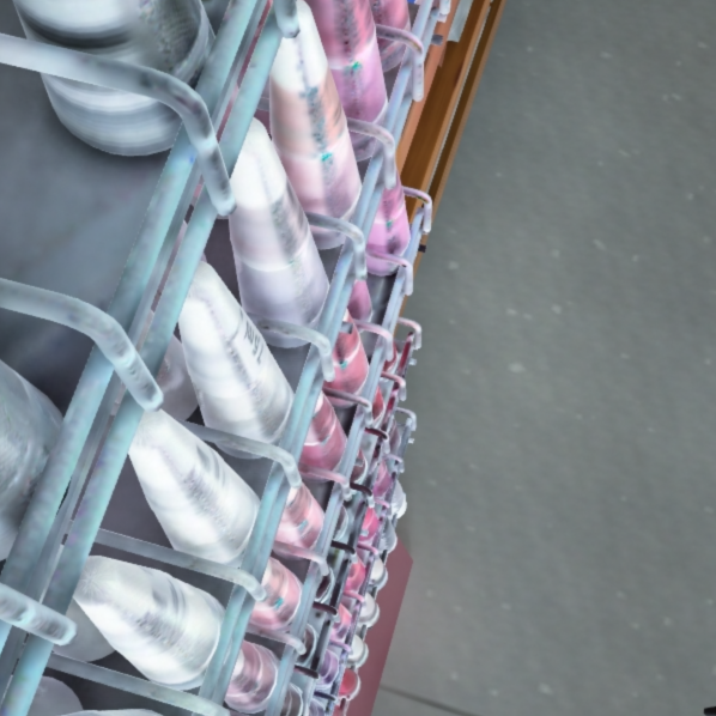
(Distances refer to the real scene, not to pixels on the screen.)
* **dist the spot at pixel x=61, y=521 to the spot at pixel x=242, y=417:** 5.1 inches
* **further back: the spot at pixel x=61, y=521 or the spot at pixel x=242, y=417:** the spot at pixel x=242, y=417
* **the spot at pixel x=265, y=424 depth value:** 11.2 inches
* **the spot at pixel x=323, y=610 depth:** 21.9 inches
